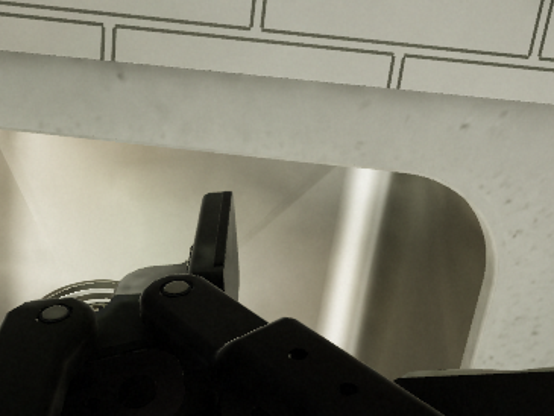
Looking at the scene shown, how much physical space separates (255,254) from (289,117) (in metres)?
0.193

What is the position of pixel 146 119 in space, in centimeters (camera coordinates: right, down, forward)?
(-4.6, -3.1, 26.6)

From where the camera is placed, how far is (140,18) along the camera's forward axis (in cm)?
25.0

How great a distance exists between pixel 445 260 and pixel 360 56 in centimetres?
14.0

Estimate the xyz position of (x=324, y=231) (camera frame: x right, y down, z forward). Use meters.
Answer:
(0.028, 0.014, 0.451)

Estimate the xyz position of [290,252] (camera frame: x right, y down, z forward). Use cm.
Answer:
(0.8, 2.7, 45.5)

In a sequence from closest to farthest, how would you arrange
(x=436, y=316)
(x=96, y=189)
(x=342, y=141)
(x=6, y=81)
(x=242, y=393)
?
(x=242, y=393) < (x=6, y=81) < (x=342, y=141) < (x=436, y=316) < (x=96, y=189)

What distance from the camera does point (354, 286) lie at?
0.461 metres

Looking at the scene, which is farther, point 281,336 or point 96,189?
point 96,189

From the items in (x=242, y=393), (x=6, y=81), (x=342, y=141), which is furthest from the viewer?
(x=342, y=141)

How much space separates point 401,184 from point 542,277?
0.442ft

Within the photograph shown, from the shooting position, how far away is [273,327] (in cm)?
10.0

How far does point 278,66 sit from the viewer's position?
0.260 m

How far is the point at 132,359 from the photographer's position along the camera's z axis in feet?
0.373

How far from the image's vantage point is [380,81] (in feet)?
0.871

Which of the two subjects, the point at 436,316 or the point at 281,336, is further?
the point at 436,316

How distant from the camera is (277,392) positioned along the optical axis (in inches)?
3.55

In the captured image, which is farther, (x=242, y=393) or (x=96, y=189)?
(x=96, y=189)

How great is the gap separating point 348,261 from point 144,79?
23.0 cm

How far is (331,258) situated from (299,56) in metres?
0.217

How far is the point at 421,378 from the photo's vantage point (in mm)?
100

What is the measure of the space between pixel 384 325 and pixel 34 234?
0.694ft

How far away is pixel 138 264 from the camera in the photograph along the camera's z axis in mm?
449
